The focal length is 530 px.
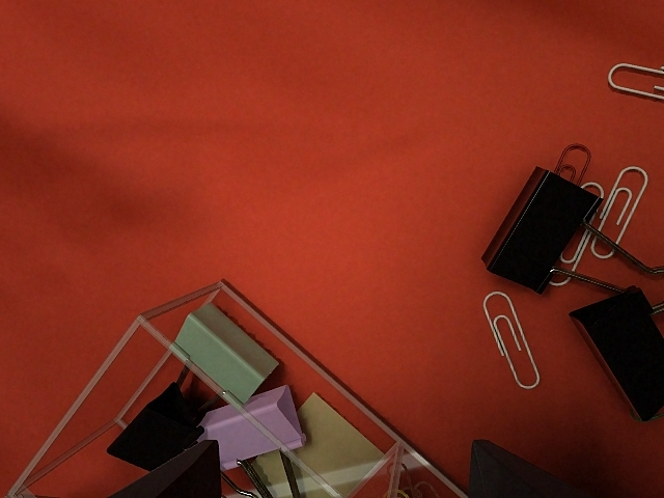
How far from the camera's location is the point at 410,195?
163 millimetres

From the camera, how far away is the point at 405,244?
165 millimetres

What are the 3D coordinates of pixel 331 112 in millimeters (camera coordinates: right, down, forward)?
(0, -42, 161)

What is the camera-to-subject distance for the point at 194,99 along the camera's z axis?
163 mm

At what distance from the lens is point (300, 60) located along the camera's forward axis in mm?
162

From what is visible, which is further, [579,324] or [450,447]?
[450,447]

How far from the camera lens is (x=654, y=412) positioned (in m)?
0.143

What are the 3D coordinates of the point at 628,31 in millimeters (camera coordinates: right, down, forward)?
(82, -60, 146)

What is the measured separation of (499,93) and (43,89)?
0.452ft

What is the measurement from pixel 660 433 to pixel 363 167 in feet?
0.389

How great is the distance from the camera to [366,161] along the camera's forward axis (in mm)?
164

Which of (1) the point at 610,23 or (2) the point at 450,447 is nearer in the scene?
(1) the point at 610,23

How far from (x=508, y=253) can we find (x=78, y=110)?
135mm

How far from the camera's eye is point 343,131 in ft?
0.529

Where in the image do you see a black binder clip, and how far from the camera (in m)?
(629, 363), 0.142 m

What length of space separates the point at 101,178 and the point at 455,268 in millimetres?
119

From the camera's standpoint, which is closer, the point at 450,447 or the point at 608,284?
the point at 608,284

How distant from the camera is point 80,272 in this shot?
0.622 feet
